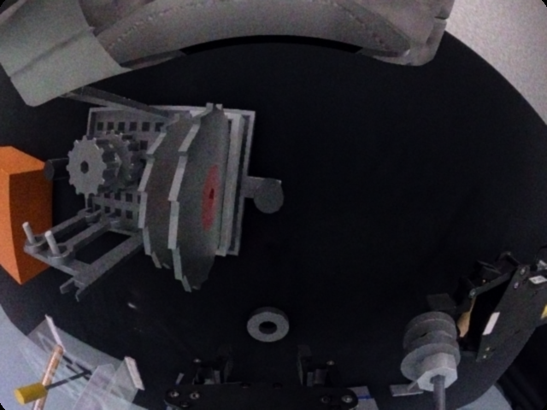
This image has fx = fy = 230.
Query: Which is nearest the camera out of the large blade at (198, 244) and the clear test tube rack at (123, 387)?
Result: large blade
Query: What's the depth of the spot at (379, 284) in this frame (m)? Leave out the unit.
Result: 0.182
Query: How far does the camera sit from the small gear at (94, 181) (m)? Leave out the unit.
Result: 0.115
